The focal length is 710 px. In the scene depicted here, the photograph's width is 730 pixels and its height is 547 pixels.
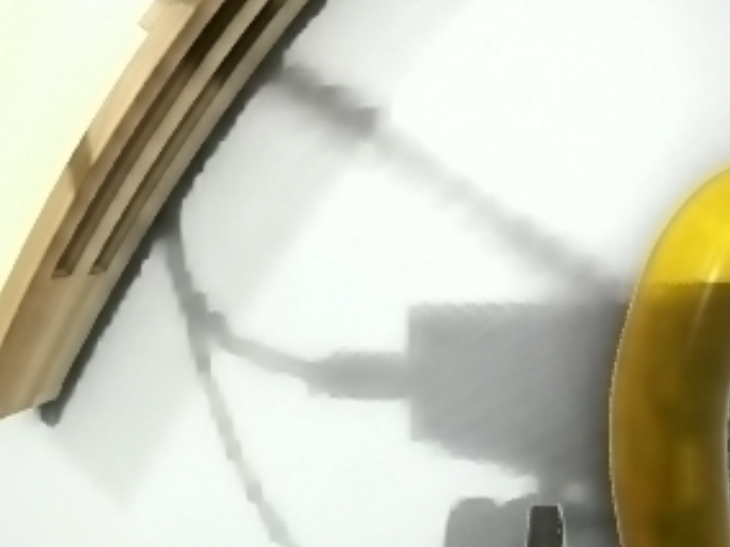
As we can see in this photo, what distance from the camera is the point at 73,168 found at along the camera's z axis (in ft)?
0.624

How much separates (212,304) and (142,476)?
72 millimetres

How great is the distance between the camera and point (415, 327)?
0.224 metres

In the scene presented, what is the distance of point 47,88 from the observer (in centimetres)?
24.9

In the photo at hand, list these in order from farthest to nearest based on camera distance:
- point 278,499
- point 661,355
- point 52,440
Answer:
point 52,440 → point 278,499 → point 661,355

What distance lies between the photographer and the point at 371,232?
226mm

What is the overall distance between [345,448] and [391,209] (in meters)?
0.079

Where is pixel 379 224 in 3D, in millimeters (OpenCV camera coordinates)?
(4, -15, 225)

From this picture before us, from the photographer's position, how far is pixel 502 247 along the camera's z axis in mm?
216

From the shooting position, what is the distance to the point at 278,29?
22.4 centimetres

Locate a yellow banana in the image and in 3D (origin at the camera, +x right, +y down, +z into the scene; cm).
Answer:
[679,409], at (8.1, 3.5, 16.9)

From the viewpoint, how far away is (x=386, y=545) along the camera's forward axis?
0.231 meters

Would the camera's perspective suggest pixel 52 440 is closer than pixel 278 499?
No

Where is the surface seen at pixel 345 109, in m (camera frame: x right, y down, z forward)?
(-0.007, -0.052, 0.226)

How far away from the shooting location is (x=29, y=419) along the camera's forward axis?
0.866 ft

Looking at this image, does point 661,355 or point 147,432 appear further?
point 147,432

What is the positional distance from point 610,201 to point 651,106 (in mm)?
33

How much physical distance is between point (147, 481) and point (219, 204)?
0.104m
